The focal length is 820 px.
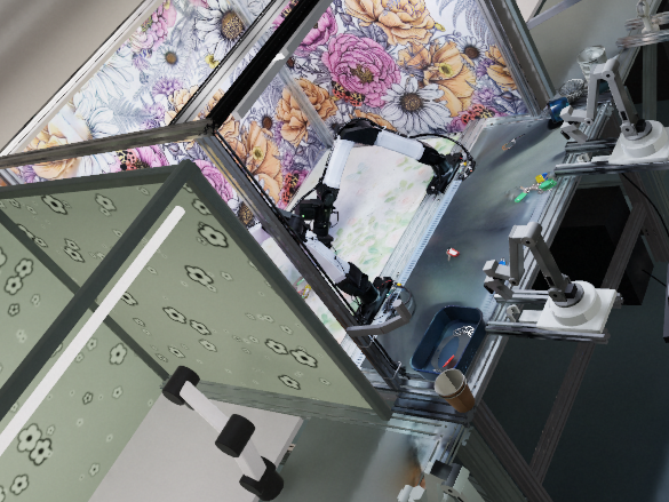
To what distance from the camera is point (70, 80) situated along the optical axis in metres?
2.721

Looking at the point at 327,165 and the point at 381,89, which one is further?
the point at 381,89

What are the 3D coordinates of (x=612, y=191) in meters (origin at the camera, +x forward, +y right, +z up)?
(3.016, 1.009, 0.215)

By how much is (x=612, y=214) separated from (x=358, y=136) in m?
0.966

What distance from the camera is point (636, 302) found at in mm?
3152

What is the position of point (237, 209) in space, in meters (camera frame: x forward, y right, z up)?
(3.306, -0.393, 0.166)

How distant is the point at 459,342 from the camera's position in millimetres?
2369

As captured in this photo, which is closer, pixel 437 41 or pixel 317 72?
pixel 437 41

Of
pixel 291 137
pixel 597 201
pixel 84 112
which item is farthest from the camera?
pixel 291 137

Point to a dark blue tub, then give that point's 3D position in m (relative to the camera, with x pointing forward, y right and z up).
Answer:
[421, 358], at (2.365, 0.250, -0.311)

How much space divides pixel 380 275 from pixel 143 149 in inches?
38.78

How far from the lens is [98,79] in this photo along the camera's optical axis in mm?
2864

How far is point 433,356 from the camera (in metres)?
2.381

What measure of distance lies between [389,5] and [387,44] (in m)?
0.176

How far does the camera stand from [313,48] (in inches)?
129.90

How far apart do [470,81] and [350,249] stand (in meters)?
0.762

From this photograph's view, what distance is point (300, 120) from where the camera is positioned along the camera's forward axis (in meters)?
3.571

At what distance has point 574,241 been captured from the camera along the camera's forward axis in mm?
3047

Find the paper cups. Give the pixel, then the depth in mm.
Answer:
[450, 388], 2208 mm
